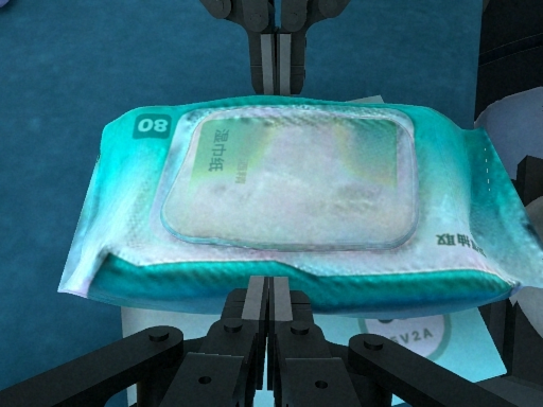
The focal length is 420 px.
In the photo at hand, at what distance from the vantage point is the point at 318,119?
0.605 ft

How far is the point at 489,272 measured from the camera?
0.165m

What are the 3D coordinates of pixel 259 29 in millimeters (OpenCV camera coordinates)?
(-6, -85, 204)

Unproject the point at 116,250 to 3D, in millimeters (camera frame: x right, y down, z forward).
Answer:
(-60, 18, 162)

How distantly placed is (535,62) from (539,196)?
17.11 inches

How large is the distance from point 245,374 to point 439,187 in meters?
0.120

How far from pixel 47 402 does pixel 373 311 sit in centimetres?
12.4

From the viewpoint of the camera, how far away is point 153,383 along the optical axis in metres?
0.101

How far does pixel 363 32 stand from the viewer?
413 millimetres

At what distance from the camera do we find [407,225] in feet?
0.544

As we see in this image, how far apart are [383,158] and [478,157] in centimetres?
6.4

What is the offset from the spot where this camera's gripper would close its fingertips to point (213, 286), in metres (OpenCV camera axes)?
(-0.021, -0.006, 0.012)

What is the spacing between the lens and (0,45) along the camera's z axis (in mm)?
408

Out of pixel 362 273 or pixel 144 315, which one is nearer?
pixel 362 273

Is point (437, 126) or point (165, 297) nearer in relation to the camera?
point (165, 297)

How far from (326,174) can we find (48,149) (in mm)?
275

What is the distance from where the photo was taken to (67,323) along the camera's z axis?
0.286m

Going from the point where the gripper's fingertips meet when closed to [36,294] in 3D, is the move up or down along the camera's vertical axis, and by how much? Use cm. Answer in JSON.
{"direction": "down", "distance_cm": 2.6}

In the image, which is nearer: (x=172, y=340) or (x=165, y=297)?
(x=172, y=340)

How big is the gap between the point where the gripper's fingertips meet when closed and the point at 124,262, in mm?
58

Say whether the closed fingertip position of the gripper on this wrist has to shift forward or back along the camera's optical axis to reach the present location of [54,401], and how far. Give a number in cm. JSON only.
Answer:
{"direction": "back", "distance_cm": 6.9}

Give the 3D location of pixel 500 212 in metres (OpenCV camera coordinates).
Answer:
(0.103, 0.004, 0.190)

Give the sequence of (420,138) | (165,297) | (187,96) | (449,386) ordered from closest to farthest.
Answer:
1. (449,386)
2. (165,297)
3. (420,138)
4. (187,96)

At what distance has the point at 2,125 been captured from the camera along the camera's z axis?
14.31 inches

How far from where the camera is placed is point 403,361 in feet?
0.320

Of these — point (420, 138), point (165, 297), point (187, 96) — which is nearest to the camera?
point (165, 297)

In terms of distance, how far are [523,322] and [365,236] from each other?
176 mm
